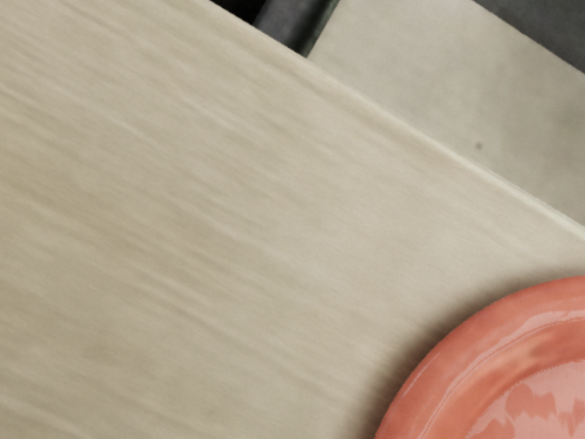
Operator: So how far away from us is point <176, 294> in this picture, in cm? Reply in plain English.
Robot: That's 22.8 cm.
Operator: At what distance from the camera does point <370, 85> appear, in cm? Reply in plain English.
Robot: Estimated at 40.1 cm.
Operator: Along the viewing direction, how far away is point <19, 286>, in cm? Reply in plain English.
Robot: It's about 22.4 cm away.
